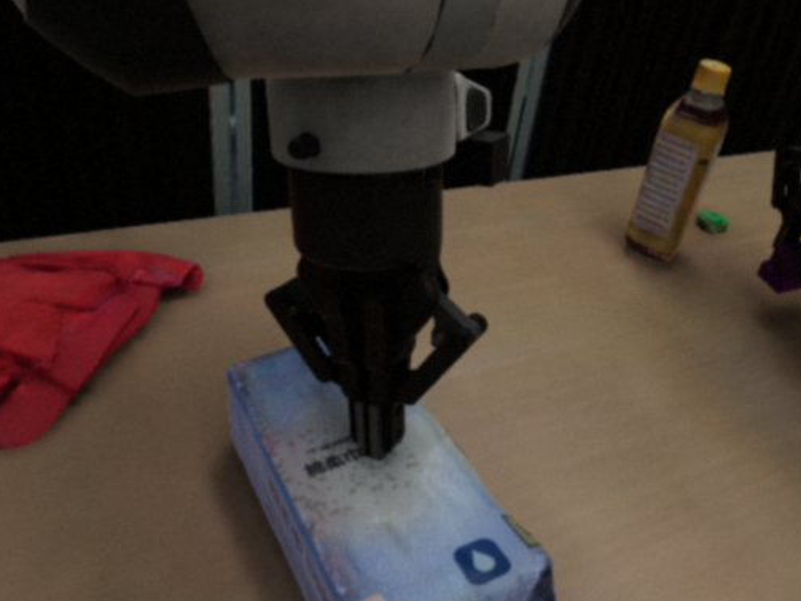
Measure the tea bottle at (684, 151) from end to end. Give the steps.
Real span ≈ 17.9 cm
Edges: (649, 258), (705, 92)
Span in pixels = √((705 - 649)² + (258 - 92)²) = 175 px
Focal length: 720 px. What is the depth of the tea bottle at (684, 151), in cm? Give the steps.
Distance = focal length · real span / span in pixels = 720 · 17.9 / 175 = 73.6 cm
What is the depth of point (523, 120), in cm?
131.2
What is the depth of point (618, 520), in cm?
49.1
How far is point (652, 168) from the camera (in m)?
0.714
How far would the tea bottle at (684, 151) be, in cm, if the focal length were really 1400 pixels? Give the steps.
Distance = focal length · real span / span in pixels = 1400 · 17.9 / 175 = 143.2 cm
